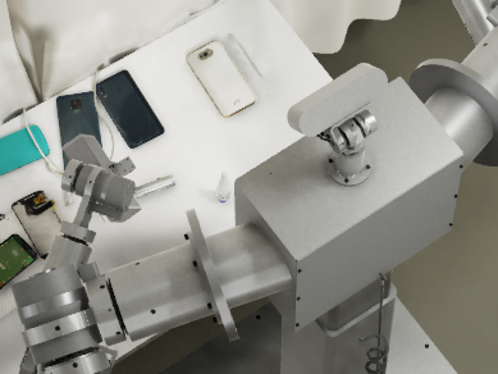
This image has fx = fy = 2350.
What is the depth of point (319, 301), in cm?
381.6
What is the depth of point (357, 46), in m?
5.503
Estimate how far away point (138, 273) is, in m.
3.673
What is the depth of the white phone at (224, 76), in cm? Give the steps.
True size ~ 8.0 cm
Endpoints: (204, 90), (237, 68)
Size in pixels = sqrt((237 - 204)**2 + (90 - 68)**2) = 40 px
Distance = focal length * true size / size in pixels = 2350 * 8.0 / 40 = 470.0 cm
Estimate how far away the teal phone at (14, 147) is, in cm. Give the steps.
True size ~ 7.1 cm
Endpoints: (8, 134), (22, 166)
Size in pixels = sqrt((22 - 8)**2 + (166 - 134)**2) = 35 px
Distance = focal length * true size / size in pixels = 2350 * 7.1 / 35 = 476.7 cm
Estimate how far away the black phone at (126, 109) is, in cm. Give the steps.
True size ~ 7.9 cm
Endpoints: (111, 119), (145, 99)
Size in pixels = sqrt((145 - 111)**2 + (119 - 99)**2) = 39 px
Distance = focal length * true size / size in pixels = 2350 * 7.9 / 39 = 476.0 cm
